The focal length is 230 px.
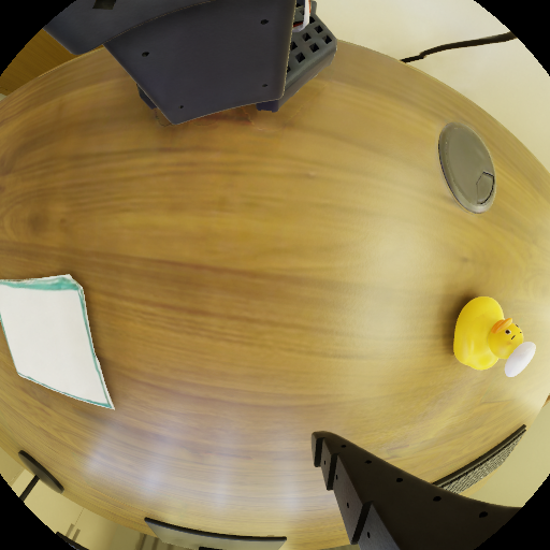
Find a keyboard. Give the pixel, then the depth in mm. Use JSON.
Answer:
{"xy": [443, 479], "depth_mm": 185}

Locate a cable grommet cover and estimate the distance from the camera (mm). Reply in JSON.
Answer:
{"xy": [459, 175], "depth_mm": 115}

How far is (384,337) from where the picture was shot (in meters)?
0.133

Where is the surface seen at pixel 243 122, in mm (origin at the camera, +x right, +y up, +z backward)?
(-17, 82, -107)

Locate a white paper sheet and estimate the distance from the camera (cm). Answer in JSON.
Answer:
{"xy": [58, 346], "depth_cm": 12.0}

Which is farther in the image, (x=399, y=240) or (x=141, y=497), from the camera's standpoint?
(x=141, y=497)

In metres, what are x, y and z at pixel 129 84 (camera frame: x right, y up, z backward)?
(-0.095, 0.124, -0.095)

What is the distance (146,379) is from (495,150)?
1.066ft

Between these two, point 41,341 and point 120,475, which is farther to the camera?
point 120,475

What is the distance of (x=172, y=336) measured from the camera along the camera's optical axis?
125mm

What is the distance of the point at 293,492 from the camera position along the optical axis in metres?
0.163

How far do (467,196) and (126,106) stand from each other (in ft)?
0.766

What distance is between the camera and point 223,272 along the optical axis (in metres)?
0.120

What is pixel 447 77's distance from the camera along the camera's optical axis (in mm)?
398

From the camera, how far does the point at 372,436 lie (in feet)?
0.495

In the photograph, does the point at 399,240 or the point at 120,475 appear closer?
the point at 399,240

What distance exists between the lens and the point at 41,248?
0.109 meters

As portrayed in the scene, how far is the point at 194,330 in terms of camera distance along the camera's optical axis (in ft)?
0.411

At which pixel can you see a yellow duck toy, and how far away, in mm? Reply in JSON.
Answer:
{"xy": [485, 324], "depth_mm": 110}

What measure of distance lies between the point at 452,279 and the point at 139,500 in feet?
1.382

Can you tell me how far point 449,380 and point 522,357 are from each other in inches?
3.19
